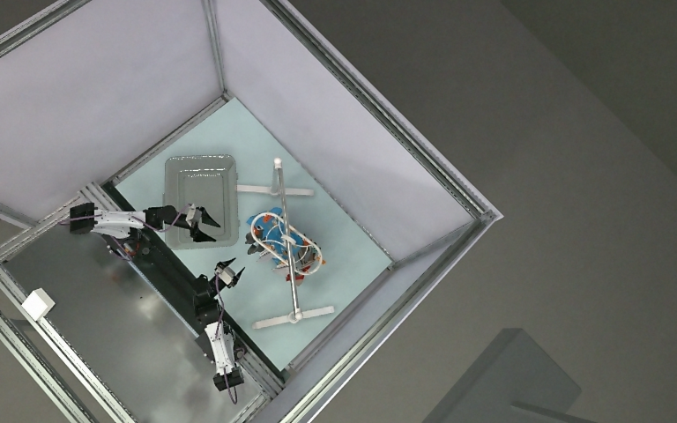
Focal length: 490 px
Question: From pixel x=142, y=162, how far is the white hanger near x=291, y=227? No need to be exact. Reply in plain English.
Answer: 0.9 m

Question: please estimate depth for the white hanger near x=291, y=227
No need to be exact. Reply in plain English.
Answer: I'd estimate 1.9 m.

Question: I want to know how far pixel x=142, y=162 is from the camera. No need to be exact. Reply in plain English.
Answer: I'd say 2.3 m.

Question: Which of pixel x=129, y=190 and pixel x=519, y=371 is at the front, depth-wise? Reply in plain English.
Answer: Pixel x=519, y=371, I think.

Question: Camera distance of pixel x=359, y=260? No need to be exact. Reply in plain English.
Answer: Roughly 2.3 m from the viewpoint.

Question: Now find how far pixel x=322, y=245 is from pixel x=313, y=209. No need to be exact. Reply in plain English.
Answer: Just about 0.2 m.

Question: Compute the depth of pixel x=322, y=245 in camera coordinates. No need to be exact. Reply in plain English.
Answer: Close to 2.3 m.

